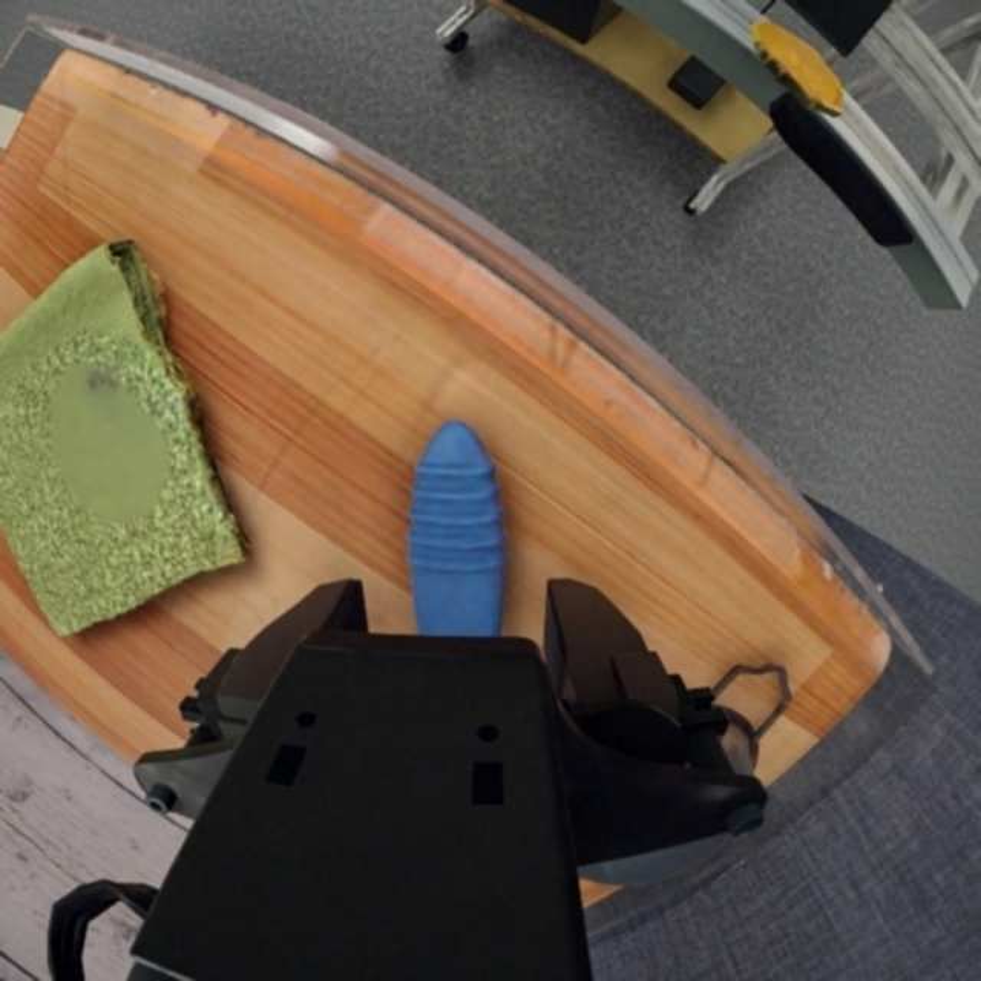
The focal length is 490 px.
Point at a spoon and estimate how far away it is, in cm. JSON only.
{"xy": [472, 598], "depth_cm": 11.3}
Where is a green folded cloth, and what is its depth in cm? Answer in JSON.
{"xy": [132, 491], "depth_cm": 11.3}
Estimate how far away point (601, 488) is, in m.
0.12
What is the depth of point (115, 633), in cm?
13.9
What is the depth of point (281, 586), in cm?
13.1
